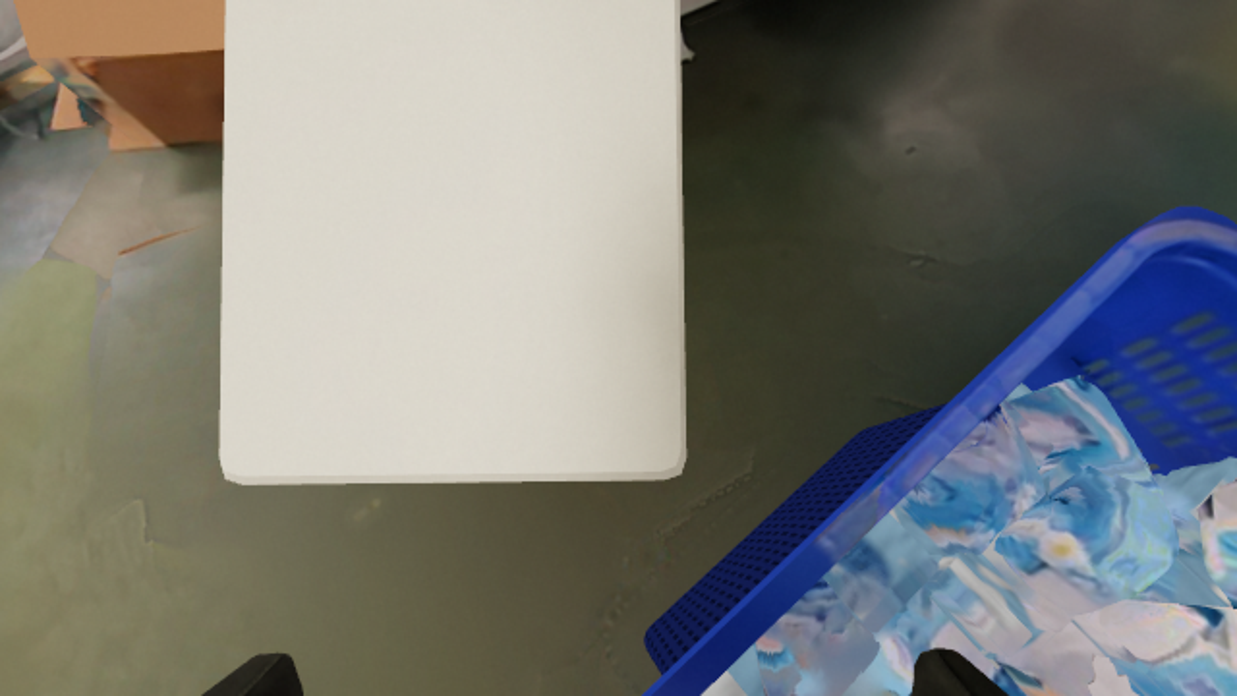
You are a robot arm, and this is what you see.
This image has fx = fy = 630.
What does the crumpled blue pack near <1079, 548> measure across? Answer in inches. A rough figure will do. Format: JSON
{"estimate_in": 5}
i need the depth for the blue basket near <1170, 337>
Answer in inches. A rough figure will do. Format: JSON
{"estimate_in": 24}
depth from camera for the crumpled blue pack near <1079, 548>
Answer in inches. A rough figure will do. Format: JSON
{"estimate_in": 23}
